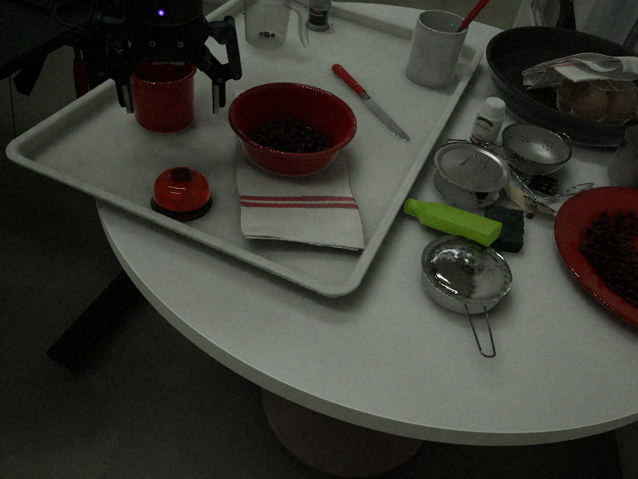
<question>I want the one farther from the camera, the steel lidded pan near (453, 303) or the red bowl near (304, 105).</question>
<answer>the red bowl</answer>
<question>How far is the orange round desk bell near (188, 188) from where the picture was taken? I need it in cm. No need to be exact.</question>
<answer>about 65 cm</answer>
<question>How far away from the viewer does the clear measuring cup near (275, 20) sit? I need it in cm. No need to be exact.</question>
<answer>about 93 cm</answer>
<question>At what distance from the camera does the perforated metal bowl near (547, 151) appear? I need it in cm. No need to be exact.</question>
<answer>about 84 cm</answer>
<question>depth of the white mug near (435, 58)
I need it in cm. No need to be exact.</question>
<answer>about 91 cm</answer>
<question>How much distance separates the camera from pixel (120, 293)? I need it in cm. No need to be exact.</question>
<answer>about 141 cm</answer>
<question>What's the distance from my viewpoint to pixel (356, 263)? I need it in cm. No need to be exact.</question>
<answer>about 64 cm</answer>
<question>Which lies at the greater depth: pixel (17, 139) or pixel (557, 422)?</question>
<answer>pixel (17, 139)</answer>
